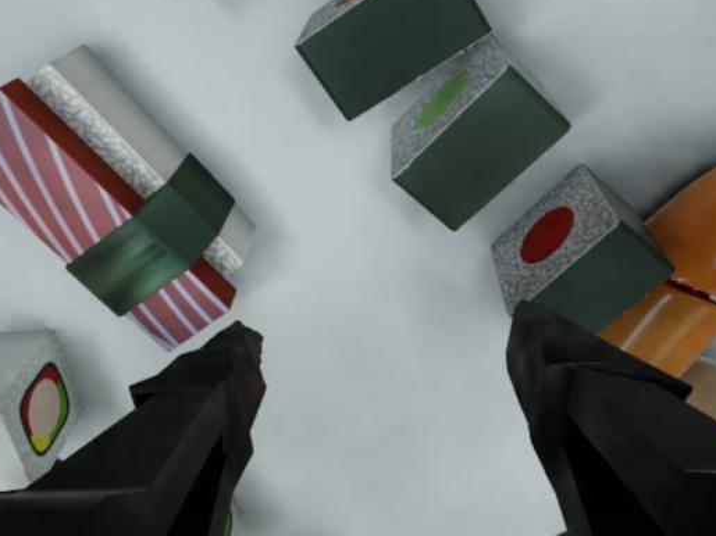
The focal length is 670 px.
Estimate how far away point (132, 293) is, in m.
0.176
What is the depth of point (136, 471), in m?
0.080
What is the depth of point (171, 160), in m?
0.184
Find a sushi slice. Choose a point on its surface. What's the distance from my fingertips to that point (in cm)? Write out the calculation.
Where the fingertips would meet: at (386, 335), depth ≈ 13.5 cm
Sushi slice: at (428, 145), depth ≈ 15.0 cm
Ahead = object depth − fingertip depth = 15.0 − 13.5 = 1.5 cm
Right of the fingertips ≈ 1.0 cm
Down from the fingertips ≈ -4.0 cm
Total distance = √(ahead² + right² + down²) = √(1.5² + 1.0² + (-4.0)²) = 4.4 cm
